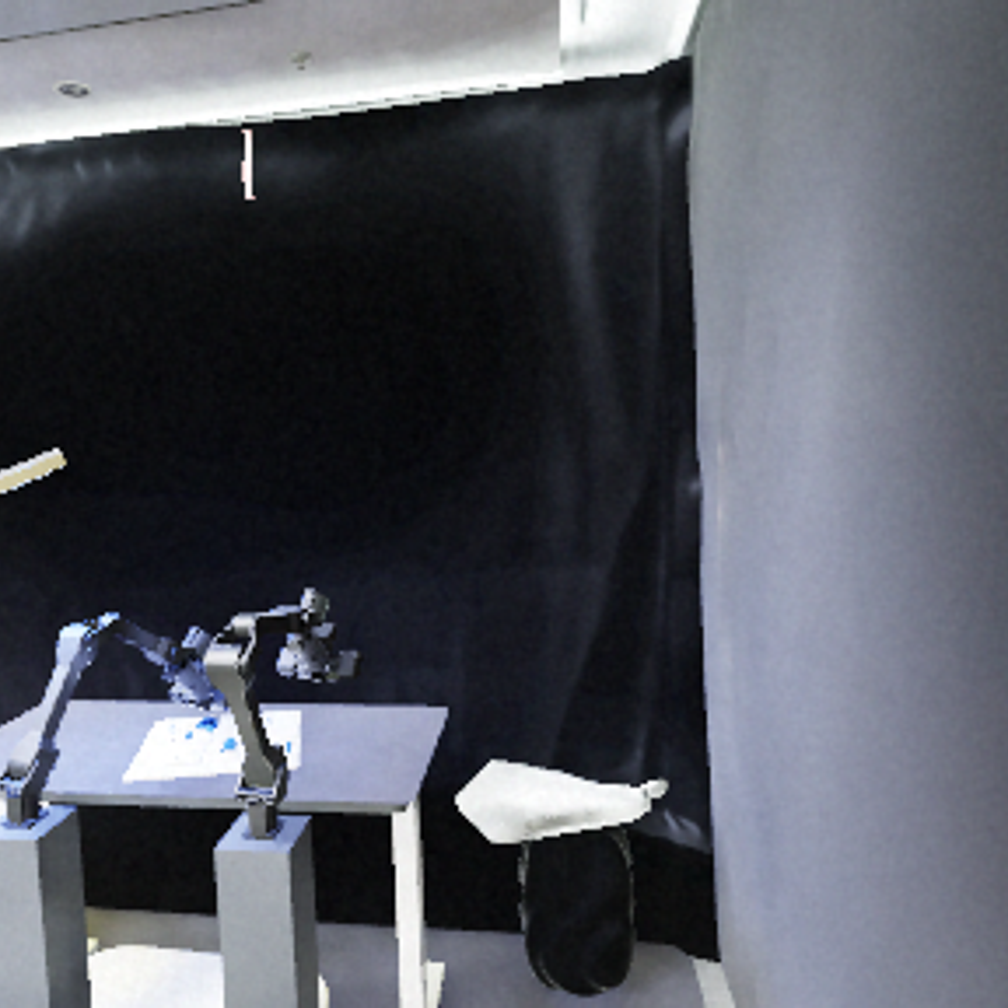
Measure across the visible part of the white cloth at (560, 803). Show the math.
Physical span ≈ 48.6 cm
Endpoints: (459, 803), (650, 803)
Apparent span = 650 - 459 = 191 px
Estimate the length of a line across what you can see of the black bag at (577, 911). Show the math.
Physical span ≈ 29.2 cm
Endpoints: (521, 915), (633, 908)
Apparent span = sqrt((633 - 521)^2 + (915 - 908)^2) = 112 px
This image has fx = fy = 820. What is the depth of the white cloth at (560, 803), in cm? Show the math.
Distance = focal length * physical span / apparent span = 820 * 48.6 / 191 = 208.6 cm
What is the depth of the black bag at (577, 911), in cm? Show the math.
Distance = focal length * physical span / apparent span = 820 * 29.2 / 112 = 213.8 cm
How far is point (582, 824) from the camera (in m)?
2.030
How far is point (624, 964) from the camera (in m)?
2.147
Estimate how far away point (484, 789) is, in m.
2.134
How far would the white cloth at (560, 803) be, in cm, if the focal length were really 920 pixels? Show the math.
Distance = focal length * physical span / apparent span = 920 * 48.6 / 191 = 234.1 cm
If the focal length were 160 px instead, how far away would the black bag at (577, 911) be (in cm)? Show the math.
Distance = focal length * physical span / apparent span = 160 * 29.2 / 112 = 41.7 cm
